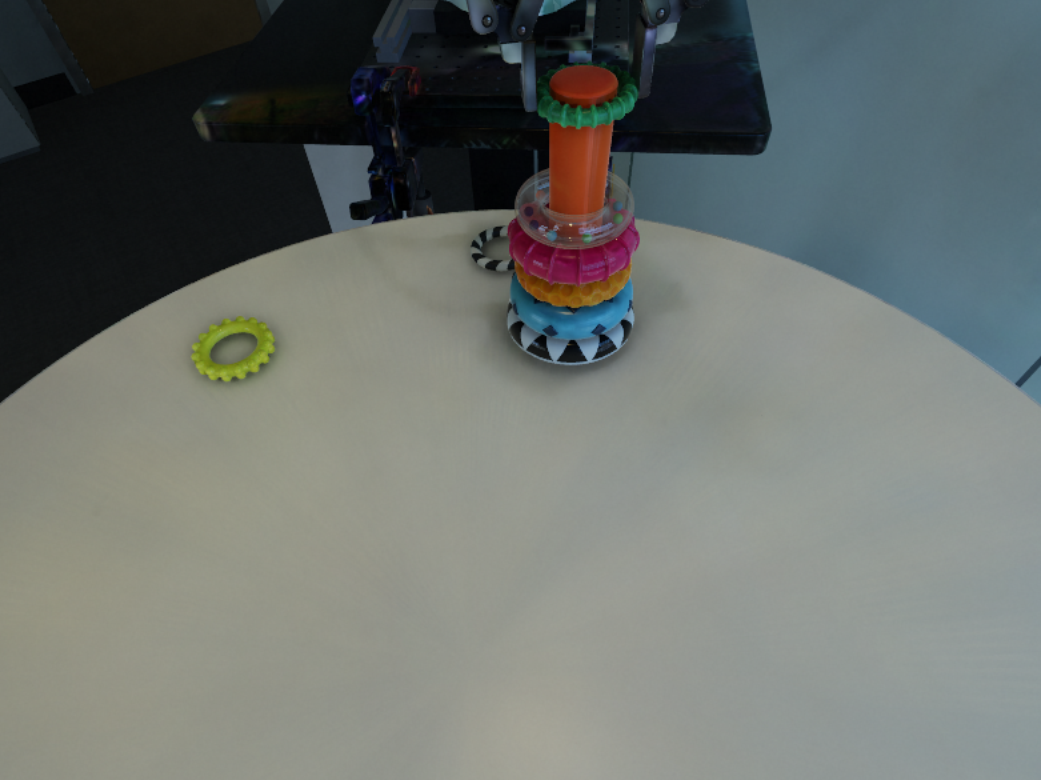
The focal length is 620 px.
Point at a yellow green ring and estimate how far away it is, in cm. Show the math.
Location: (204, 364)
Edges: (196, 367), (269, 330)
Apparent size = √((269 - 196)² + (367 - 330)²) = 82 px
Real size ≈ 6.5 cm
Distance = focal length · real size / apparent size = 620 · 6.5 / 82 = 49.1 cm
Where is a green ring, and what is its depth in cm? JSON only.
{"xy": [549, 104], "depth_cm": 36.0}
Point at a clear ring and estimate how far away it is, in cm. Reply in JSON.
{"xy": [591, 223], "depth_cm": 40.5}
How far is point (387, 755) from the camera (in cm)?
34.7
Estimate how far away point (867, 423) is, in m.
0.455
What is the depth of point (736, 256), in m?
0.564
